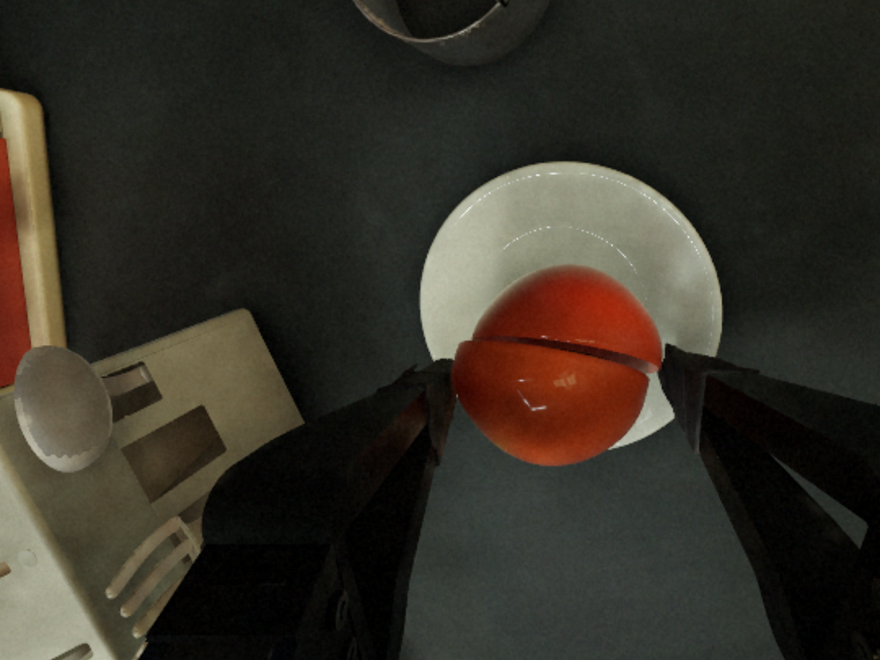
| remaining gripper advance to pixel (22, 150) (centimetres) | 8 |
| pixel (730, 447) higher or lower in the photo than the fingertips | lower |
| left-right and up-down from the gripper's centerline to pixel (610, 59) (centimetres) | right 2, then up 8 |
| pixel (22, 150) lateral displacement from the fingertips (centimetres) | left 22 |
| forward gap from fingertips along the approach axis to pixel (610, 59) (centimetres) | 4 |
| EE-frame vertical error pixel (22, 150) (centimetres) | up 5 |
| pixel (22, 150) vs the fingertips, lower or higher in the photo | higher |
